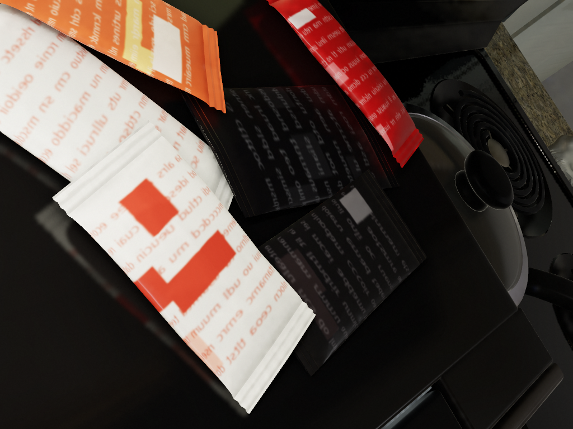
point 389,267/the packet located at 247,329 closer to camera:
packet located at 247,329
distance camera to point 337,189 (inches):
14.0
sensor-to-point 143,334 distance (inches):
10.1
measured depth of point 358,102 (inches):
15.5
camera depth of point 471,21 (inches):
43.2
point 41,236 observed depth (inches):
9.8
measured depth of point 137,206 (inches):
10.4
